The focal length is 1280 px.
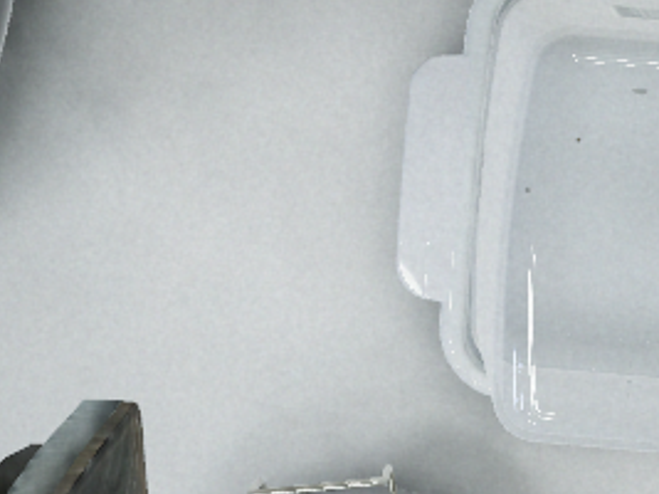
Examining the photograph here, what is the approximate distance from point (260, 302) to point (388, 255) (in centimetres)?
3.4

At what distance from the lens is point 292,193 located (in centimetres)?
31.4

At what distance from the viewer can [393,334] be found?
0.318 m

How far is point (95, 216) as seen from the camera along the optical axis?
1.053 ft

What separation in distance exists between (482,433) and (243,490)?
0.064m

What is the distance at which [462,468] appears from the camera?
32.4 centimetres

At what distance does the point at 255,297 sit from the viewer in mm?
321

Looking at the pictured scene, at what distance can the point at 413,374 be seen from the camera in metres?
0.320

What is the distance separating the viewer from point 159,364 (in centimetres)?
32.8

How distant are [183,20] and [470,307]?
3.74 inches

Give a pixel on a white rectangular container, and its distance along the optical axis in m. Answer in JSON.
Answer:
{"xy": [433, 95], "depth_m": 0.282}

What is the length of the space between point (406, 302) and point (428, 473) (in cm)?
4.6

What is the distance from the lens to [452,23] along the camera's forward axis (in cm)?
30.0

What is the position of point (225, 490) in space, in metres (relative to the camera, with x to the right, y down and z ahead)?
(-0.027, 0.063, 0.333)

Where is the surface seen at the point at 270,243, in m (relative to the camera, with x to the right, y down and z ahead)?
(-0.014, -0.001, 0.317)
